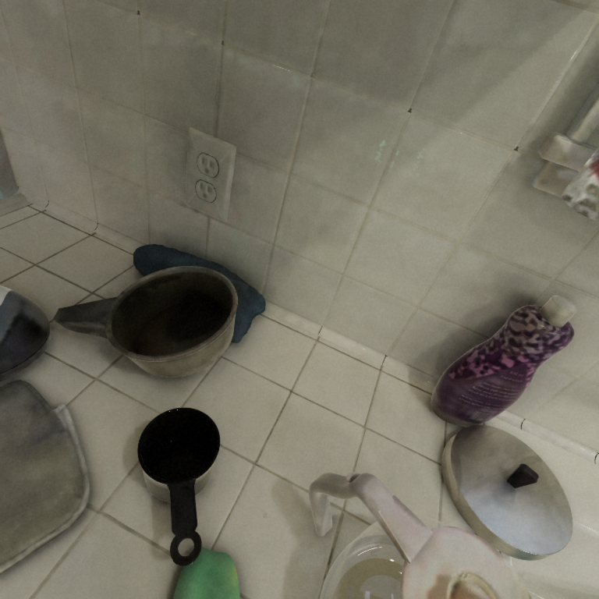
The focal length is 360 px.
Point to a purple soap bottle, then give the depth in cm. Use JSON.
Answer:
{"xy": [497, 362], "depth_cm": 43.5}

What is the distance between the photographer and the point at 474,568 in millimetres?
250

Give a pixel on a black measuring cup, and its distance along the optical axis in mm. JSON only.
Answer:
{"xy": [194, 448], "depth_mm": 408}

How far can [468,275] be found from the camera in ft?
1.481

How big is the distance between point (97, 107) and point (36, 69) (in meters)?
0.106

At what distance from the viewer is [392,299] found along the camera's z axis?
51.2cm

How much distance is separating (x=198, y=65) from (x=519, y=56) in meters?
0.342

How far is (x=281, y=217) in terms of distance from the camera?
1.651 feet

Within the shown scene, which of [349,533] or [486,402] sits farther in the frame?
[486,402]

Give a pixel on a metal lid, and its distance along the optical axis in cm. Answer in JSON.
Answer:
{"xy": [480, 462], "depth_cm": 45.9}

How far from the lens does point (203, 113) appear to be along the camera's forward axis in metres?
0.459

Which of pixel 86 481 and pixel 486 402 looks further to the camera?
pixel 486 402

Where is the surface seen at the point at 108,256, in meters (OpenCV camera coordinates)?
(-0.327, -0.074, 0.610)

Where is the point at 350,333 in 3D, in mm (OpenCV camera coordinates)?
(83, 55, 578)

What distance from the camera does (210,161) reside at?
0.485 metres

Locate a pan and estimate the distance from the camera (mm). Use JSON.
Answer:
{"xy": [160, 328], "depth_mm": 511}

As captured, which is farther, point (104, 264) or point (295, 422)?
point (104, 264)

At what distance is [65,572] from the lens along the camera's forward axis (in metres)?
0.308

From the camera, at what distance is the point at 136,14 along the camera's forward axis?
0.420m

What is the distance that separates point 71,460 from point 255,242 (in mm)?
351

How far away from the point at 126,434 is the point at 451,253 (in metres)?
0.441
